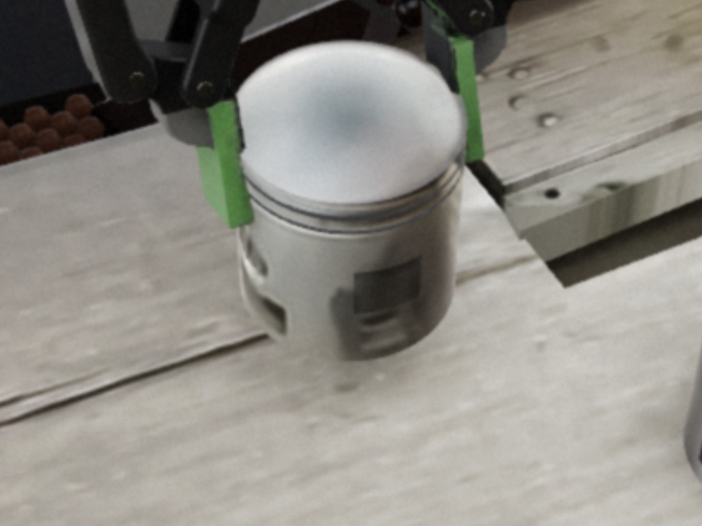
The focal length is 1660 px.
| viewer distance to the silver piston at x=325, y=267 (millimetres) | 467 |
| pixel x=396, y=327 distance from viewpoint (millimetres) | 490 |
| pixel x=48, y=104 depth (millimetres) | 1140 |
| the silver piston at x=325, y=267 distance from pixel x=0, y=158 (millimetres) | 660 |
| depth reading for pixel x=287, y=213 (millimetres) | 456 |
